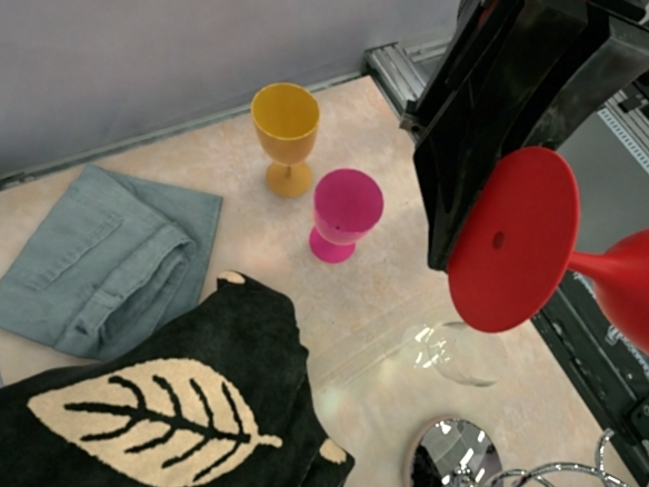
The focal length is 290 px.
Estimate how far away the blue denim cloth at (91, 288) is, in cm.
40.2
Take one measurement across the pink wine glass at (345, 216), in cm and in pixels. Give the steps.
Real size ≈ 8.0 cm
Opposite edges: (312, 213), (379, 219)
Size in pixels = √((379 − 312)² + (219 − 213)²) = 67 px
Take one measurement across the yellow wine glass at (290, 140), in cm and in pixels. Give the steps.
Real size ≈ 7.2 cm
Opposite edges: (259, 140), (316, 140)
Size in pixels = 316 − 259 = 57 px
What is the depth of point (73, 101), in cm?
43.9
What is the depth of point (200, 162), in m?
0.487
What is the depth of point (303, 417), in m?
0.321
